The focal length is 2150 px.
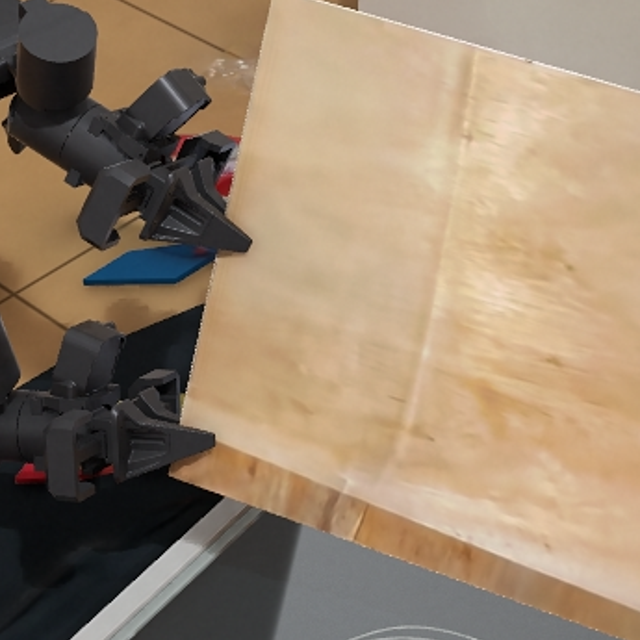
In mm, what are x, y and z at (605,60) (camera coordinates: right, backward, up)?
(284, -2141, 258)

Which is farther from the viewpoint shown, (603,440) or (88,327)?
(88,327)

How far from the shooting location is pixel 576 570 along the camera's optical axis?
1.554 m

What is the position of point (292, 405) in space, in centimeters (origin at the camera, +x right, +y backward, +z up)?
(-2.1, -160.3, -6.3)

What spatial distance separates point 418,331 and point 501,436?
9.7 centimetres

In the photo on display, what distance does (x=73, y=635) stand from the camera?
5.557 ft

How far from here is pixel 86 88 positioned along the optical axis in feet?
5.150

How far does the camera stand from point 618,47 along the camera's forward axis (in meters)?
2.134

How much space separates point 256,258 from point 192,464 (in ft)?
0.567

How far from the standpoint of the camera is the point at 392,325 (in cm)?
156.2

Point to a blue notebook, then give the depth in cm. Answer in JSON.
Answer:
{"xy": [115, 273], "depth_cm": 204.6}

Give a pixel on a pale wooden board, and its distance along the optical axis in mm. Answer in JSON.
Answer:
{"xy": [563, 307], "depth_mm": 1514}

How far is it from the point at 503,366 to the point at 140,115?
12.64 inches

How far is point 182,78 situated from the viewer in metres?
1.576

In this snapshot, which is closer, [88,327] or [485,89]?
[485,89]

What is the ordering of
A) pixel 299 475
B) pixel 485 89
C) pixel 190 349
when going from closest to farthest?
pixel 485 89, pixel 299 475, pixel 190 349

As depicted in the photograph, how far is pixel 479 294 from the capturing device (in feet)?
5.031

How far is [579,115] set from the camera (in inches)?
58.26

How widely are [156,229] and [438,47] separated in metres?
0.252
